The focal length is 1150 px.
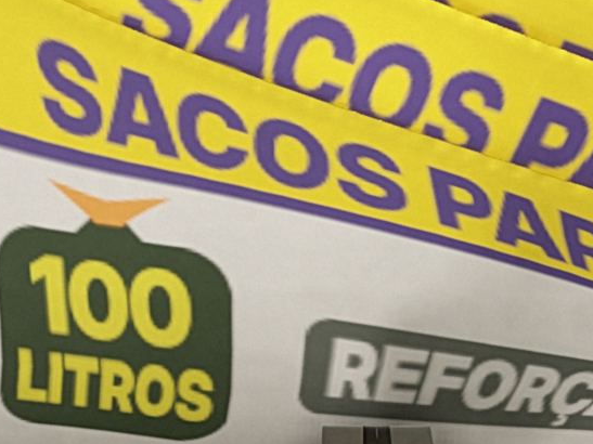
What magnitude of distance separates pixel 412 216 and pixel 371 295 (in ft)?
0.041

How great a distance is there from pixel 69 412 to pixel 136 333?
0.052 feet

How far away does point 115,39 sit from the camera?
0.439 ft

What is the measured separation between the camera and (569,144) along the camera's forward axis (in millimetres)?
140

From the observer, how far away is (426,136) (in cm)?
13.9

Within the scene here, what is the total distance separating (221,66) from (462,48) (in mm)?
29

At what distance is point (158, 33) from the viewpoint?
0.134 meters

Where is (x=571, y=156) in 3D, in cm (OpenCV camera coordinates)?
(3.4, -0.8, 14.1)

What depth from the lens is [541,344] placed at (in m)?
0.152

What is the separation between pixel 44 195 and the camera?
5.64 inches

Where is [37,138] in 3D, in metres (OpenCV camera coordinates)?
(-0.031, -0.010, 0.140)

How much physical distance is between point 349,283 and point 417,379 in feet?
0.058

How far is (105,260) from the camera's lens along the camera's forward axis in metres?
0.147

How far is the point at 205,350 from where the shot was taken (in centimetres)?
15.3

